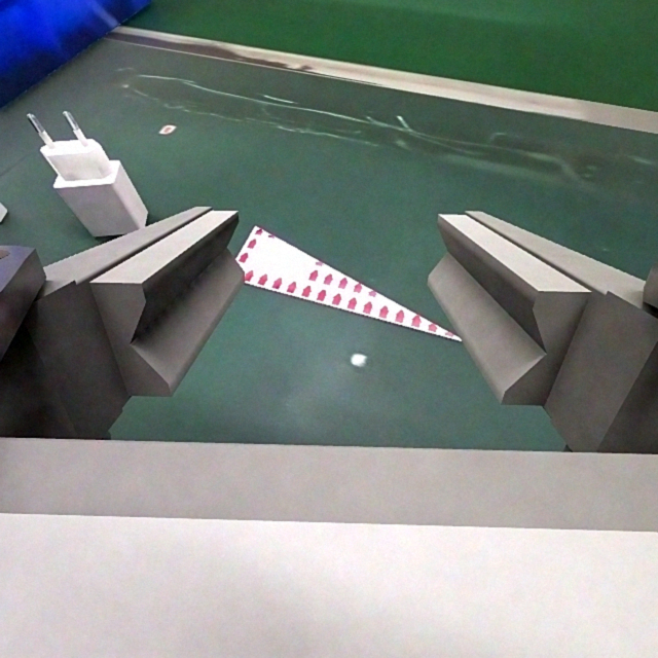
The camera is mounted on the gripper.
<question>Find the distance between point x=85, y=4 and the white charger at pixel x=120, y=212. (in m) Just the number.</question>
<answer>0.359</answer>
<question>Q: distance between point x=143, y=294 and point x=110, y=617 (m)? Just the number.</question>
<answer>0.044</answer>
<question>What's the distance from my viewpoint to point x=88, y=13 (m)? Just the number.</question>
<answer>0.403</answer>
